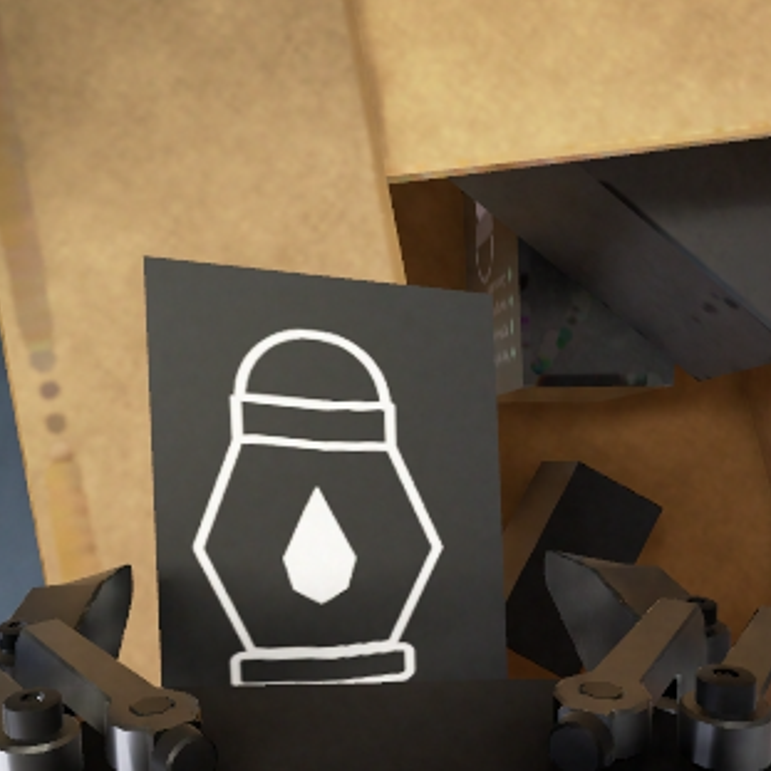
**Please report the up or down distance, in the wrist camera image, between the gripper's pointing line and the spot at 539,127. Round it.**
10 cm up

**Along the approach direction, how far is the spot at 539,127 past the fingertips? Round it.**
9 cm

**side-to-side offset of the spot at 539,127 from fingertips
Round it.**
6 cm right

